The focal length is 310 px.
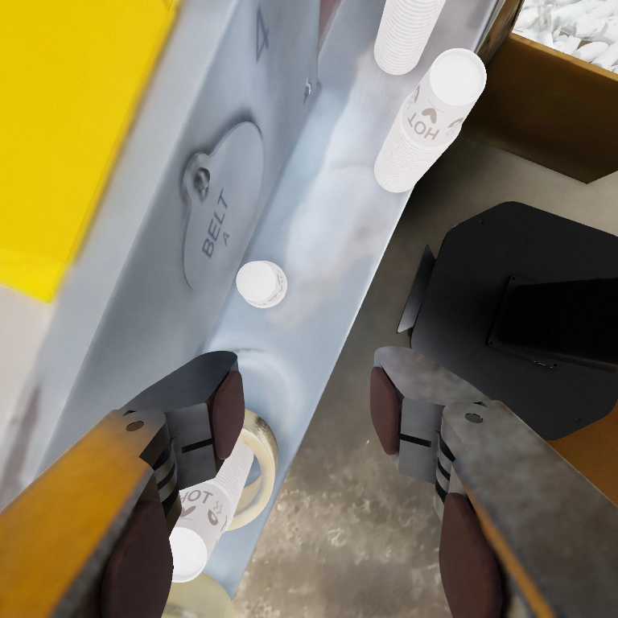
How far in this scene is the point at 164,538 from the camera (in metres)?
0.077

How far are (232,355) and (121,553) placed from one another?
9.0 cm

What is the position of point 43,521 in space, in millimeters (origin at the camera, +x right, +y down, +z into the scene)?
(-56, 45, 64)

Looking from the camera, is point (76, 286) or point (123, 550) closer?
point (123, 550)

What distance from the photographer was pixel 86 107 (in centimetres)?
11.5

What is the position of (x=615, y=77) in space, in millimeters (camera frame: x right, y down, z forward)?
(668, -505, 669)

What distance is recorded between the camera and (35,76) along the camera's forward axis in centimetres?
9.4

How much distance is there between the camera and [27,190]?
0.106m

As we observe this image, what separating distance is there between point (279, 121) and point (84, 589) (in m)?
0.286

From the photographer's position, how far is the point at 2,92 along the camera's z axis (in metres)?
0.088

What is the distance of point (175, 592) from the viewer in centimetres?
29.5

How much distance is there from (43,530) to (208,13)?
0.614 feet

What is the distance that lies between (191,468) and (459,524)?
0.089 m

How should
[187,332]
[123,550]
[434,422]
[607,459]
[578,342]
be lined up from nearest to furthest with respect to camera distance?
[123,550] < [434,422] < [187,332] < [578,342] < [607,459]

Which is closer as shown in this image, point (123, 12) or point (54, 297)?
point (123, 12)

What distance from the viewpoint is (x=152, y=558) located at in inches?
2.80

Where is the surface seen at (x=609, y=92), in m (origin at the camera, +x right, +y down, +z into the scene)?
(0.682, -0.492, 0.696)

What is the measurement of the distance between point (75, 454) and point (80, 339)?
6.8 cm

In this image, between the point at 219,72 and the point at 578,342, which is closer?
the point at 219,72

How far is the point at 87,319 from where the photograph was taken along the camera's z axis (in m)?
0.134

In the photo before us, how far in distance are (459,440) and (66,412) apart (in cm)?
16.0

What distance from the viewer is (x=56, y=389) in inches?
5.30

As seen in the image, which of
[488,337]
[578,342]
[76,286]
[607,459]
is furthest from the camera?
[607,459]
